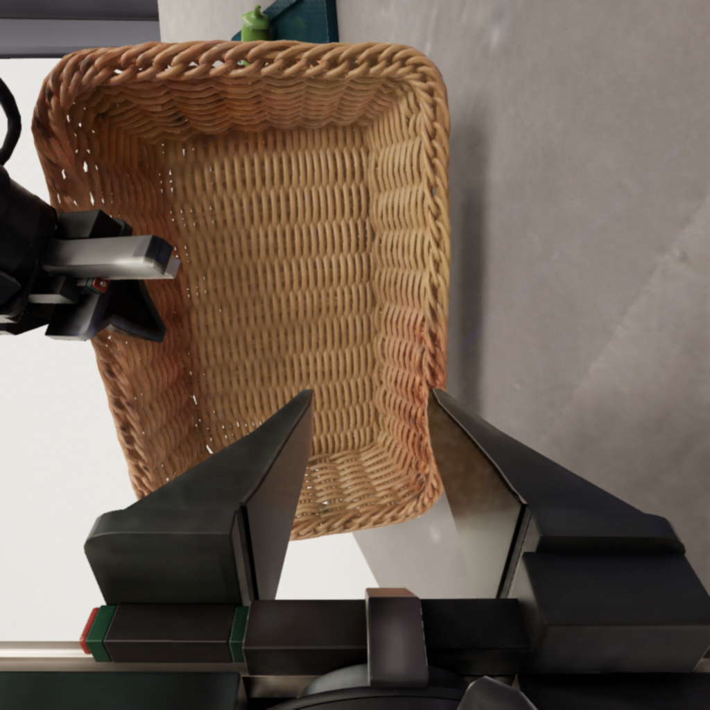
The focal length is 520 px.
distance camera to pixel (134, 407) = 0.300 m
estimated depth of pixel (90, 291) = 0.232 m
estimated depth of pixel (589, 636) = 0.085 m
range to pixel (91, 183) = 0.263 m
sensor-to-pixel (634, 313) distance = 0.251 m
